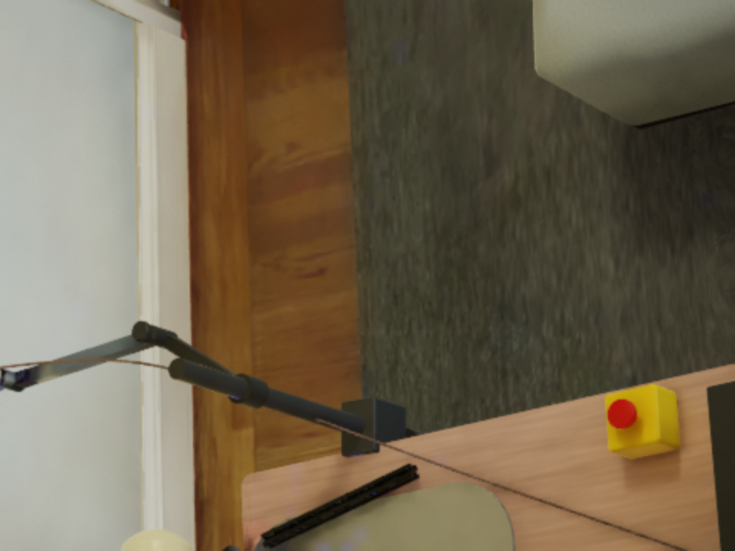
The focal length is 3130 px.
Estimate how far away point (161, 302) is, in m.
5.713
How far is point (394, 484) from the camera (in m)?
4.394
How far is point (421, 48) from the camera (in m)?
5.581
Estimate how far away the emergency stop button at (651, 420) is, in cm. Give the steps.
True span ≈ 9.5 cm
Endpoints: (606, 424), (678, 418)
Span in the image = √((678 - 606)² + (424 - 418)²) = 72 px
Distance = focal length · true span / span in the image = 3130 · 9.5 / 72 = 413.0 cm
